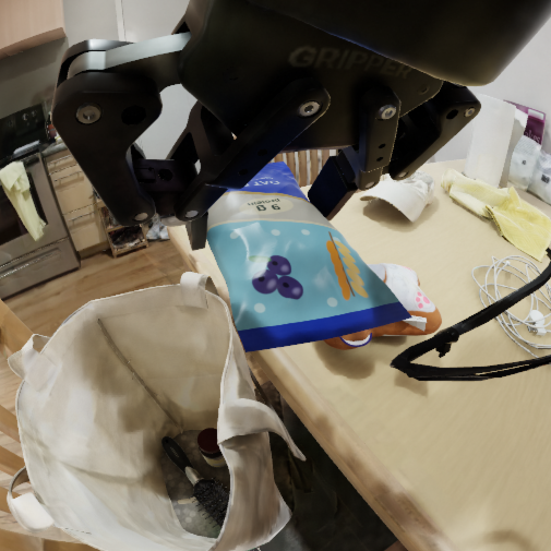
So how far is the yellow cloth near x=502, y=211 from the white charging cable near x=539, y=331, in centimeters? -> Roughly 44.1 cm
I want to know how far the black hair brush near x=211, y=491 is from the camera. Answer in centimeters. -> Roughly 36.5 cm
Tell me the distance between the spot at x=325, y=397 and the white bag near x=109, y=373. Answer in centimeters. -> Roughly 29.1 cm
Please identify which of the white bag near x=109, y=373 and the blue snack packet near x=289, y=294 is nearest the camera. -> The blue snack packet
What's the range from the camera to the yellow cloth near x=502, y=211, in centimeters? -> Roughly 56.7 cm
how far away is the white charging cable near x=539, y=331 from the camera in this shot
Answer in centimeters. -> Roughly 26.6 cm
